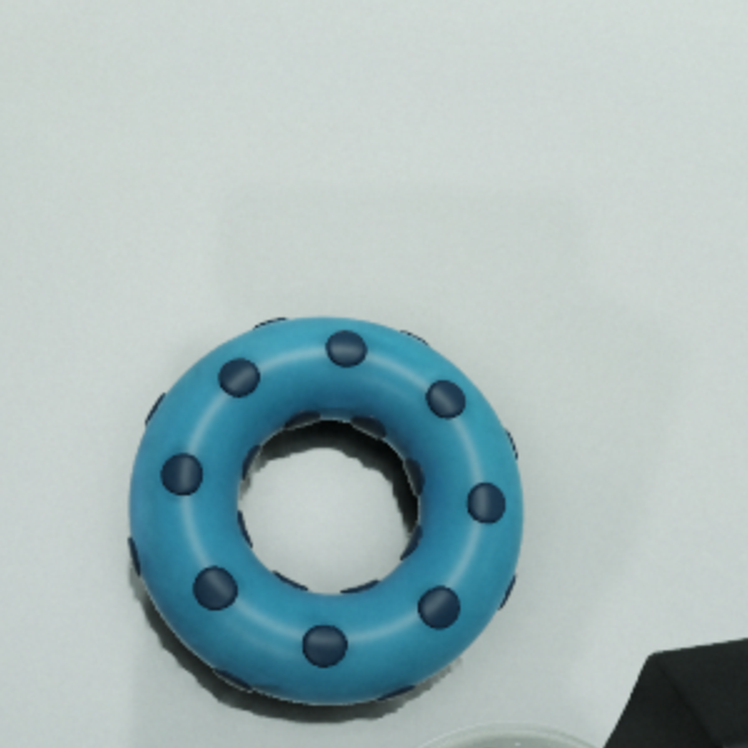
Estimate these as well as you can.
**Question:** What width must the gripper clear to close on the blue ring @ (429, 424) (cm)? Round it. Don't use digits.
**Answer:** Nine centimetres

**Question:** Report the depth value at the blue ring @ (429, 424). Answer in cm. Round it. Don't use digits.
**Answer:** Twenty-two centimetres

